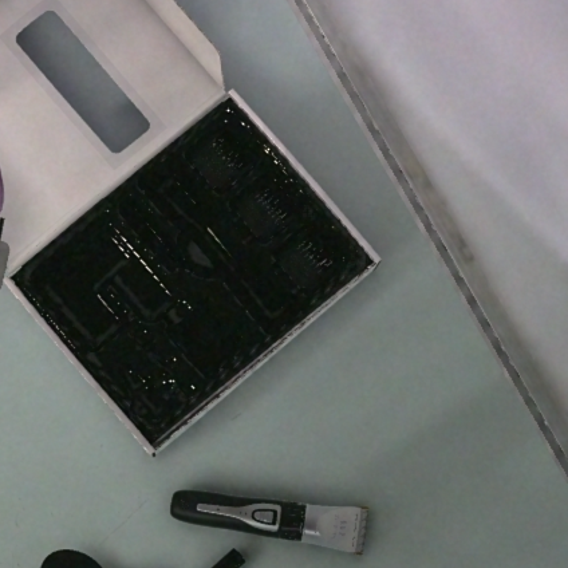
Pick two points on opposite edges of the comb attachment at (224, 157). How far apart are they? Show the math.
True size ≈ 4.5 cm
Opposite edges: (203, 176), (240, 144)
Apparent size = √((240 - 203)² + (176 - 144)²) = 49 px
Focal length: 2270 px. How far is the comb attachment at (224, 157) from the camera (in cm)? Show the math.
Distance = focal length · true size / apparent size = 2270 · 4.5 / 49 = 208.5 cm
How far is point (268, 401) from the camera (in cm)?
210.5
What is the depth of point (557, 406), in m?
2.121
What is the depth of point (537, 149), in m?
1.662
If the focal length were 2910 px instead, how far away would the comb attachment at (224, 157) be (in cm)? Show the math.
Distance = focal length · true size / apparent size = 2910 · 4.5 / 49 = 267.2 cm
